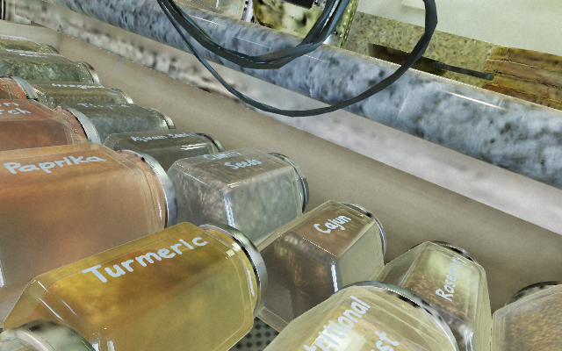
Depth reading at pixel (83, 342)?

Maybe 94 millimetres.

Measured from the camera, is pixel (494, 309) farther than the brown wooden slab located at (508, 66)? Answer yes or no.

No

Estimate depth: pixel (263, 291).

176 millimetres, roughly.

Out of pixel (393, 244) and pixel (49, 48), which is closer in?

It looks like pixel (393, 244) is nearer.

